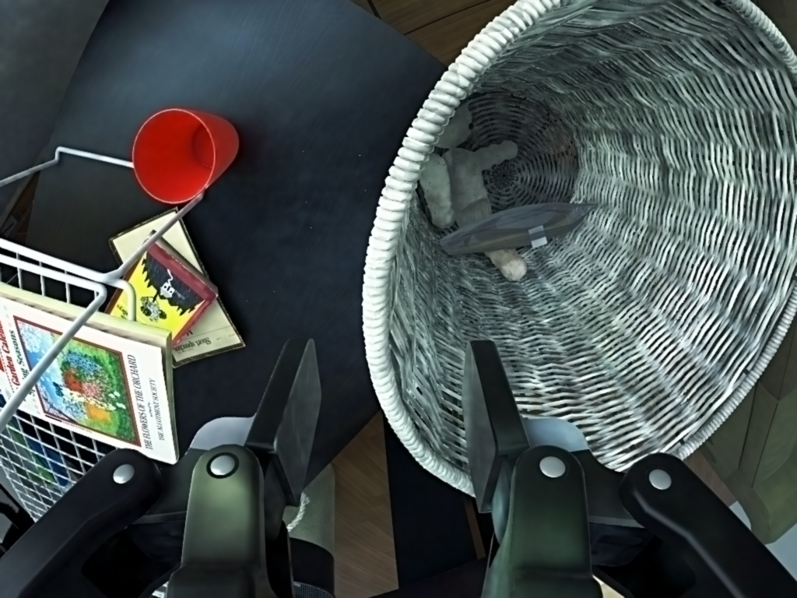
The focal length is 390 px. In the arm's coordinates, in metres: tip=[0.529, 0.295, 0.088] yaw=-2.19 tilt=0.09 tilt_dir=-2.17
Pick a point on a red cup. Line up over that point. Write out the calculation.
Red cup: pixel (201, 155)
Going straight down, the gripper lands at: (382, 308)
Offset right in the picture ≈ -0.169 m
Offset up in the picture ≈ 0.032 m
Picture right, in the arm's axes = (cos(yaw), sin(yaw)) = (cos(-2.19), sin(-2.19)) = (-0.580, -0.814)
Picture up, in the arm's axes = (-sin(yaw), cos(yaw)) = (0.814, -0.580)
Move = offset right × picture right + offset up × picture up = -0.169 × (-0.580, -0.814) + 0.032 × (0.814, -0.580) = (0.124, 0.119) m
Target = tip + move = (0.529, 0.295) + (0.124, 0.119) = (0.653, 0.414) m
Length of the move = √(0.124² + 0.119²) = 0.172 m
Lined up before the move (within 0.02 m)? 0.172 ≥ 0.02, so no
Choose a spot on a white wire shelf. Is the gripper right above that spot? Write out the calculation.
White wire shelf: pixel (72, 332)
Going straight down, the gripper lands at: (382, 308)
Offset right in the picture ≈ -0.172 m
Offset up in the picture ≈ -0.031 m
Picture right, in the arm's axes = (cos(yaw), sin(yaw)) = (cos(-2.19), sin(-2.19)) = (-0.580, -0.814)
Picture up, in the arm's axes = (-sin(yaw), cos(yaw)) = (0.814, -0.580)
Move = offset right × picture right + offset up × picture up = -0.172 × (-0.580, -0.814) + (-0.031) × (0.814, -0.580) = (0.075, 0.158) m
Target = tip + move = (0.529, 0.295) + (0.075, 0.158) = (0.604, 0.453) m
Length of the move = √(0.075² + 0.158²) = 0.175 m
Lined up (within 0.02 m)? 0.175 ≥ 0.02, so no
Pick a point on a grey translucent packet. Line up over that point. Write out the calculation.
Grey translucent packet: pixel (529, 217)
Going straight down, the gripper lands at: (382, 308)
Offset right in the picture ≈ 0.140 m
Offset up in the picture ≈ -0.024 m (as if seen from straight overhead; perspective puts the point's pixel above the landing spot)
Picture right, in the arm's axes = (cos(yaw), sin(yaw)) = (cos(-2.19), sin(-2.19)) = (-0.580, -0.814)
Picture up, in the arm's axes = (-sin(yaw), cos(yaw)) = (0.814, -0.580)
Move = offset right × picture right + offset up × picture up = 0.140 × (-0.580, -0.814) + (-0.024) × (0.814, -0.580) = (-0.101, -0.100) m
Target = tip + move = (0.529, 0.295) + (-0.101, -0.100) = (0.428, 0.195) m
Length of the move = √((-0.101)² + (-0.100)²) = 0.142 m
Lined up before the move (within 0.02 m)? 0.142 ≥ 0.02, so no
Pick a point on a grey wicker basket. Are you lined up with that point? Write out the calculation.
Grey wicker basket: pixel (526, 42)
Going straight down, the gripper lands at: (382, 308)
Offset right in the picture ≈ 0.076 m
Offset up in the picture ≈ 0.102 m
Picture right, in the arm's axes = (cos(yaw), sin(yaw)) = (cos(-2.19), sin(-2.19)) = (-0.580, -0.814)
Picture up, in the arm's axes = (-sin(yaw), cos(yaw)) = (0.814, -0.580)
Move = offset right × picture right + offset up × picture up = 0.076 × (-0.580, -0.814) + 0.102 × (0.814, -0.580) = (0.039, -0.121) m
Target = tip + move = (0.529, 0.295) + (0.039, -0.121) = (0.568, 0.174) m
Length of the move = √(0.039² + (-0.121)²) = 0.127 m
Lined up (within 0.02 m)? 0.127 ≥ 0.02, so no
